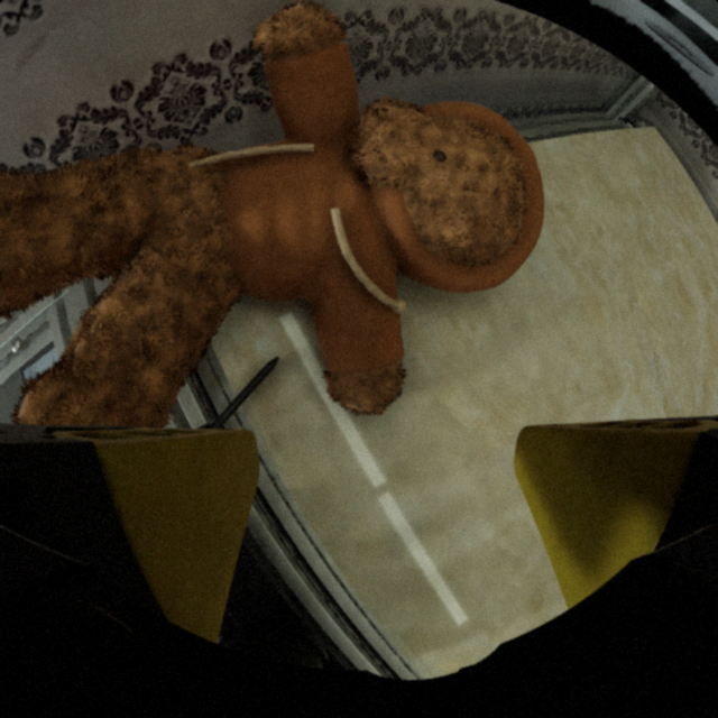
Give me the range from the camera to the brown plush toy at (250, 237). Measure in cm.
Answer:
15
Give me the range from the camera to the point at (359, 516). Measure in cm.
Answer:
19
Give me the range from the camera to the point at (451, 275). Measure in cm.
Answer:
17
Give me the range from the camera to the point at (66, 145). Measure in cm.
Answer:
12
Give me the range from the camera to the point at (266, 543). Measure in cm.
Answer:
18
